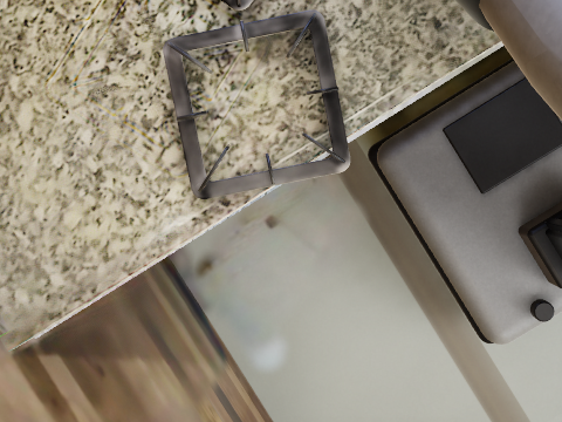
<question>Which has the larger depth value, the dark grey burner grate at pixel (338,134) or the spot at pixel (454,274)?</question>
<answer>spot at pixel (454,274)</answer>
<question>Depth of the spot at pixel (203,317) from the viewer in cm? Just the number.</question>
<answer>168</answer>
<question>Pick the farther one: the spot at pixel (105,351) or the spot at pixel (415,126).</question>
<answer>spot at pixel (415,126)</answer>
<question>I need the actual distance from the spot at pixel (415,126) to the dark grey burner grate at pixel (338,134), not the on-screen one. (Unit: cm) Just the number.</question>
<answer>68</answer>
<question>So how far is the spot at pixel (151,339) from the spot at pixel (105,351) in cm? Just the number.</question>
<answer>19</answer>
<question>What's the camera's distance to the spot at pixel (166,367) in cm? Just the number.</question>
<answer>129</answer>
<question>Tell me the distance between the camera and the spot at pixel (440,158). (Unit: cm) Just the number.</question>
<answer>146</answer>
